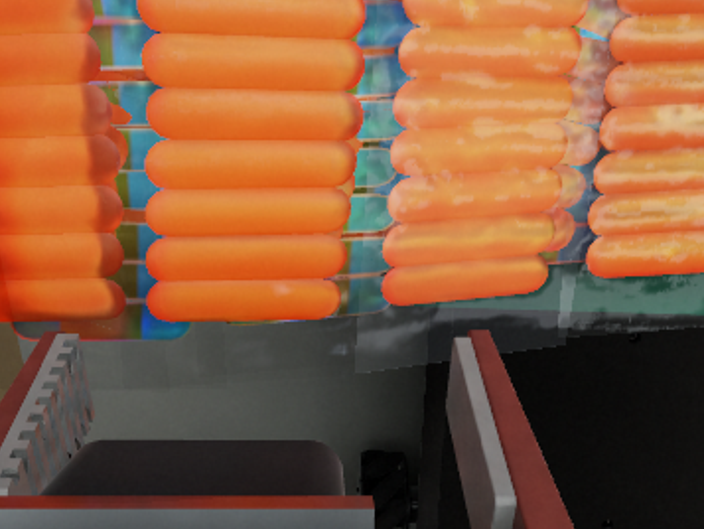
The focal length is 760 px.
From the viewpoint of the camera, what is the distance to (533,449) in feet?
0.389

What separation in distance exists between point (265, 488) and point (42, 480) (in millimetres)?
83

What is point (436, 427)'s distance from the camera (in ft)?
3.267

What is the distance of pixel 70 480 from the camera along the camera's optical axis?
0.186 ft

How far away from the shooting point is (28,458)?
0.380ft

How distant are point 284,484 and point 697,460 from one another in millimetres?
868

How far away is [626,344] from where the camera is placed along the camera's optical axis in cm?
77.9

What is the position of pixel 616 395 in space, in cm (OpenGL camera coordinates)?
(27.0, -13.5, -79.6)

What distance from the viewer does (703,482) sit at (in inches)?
32.56

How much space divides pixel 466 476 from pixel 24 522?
0.312ft

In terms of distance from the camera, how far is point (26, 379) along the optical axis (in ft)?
0.424

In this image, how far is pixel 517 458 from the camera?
117mm

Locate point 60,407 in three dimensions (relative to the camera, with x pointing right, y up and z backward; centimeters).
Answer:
(-5.1, -2.5, -13.1)

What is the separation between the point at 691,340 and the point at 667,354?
0.026m

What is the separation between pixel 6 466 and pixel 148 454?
0.062 meters

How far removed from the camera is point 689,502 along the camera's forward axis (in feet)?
2.736

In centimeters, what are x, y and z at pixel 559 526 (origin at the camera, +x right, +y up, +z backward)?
(2.8, -3.6, -10.6)

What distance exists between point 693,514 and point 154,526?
2.991 ft
